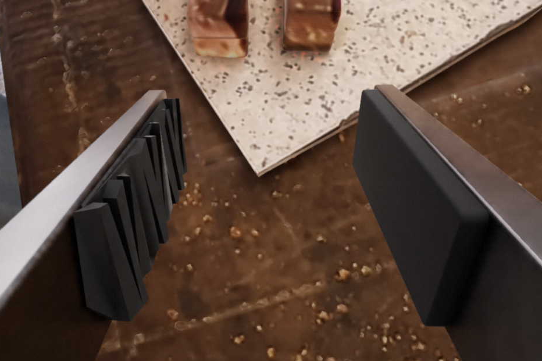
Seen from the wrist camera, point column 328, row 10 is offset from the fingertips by 0.033 meters right.
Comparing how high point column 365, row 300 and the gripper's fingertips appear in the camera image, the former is lower.
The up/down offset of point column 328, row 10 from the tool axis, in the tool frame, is 0.012 meters up.
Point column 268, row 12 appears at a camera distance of 0.232 meters.
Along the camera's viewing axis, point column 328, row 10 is 0.193 meters out.
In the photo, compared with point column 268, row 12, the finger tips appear lower.
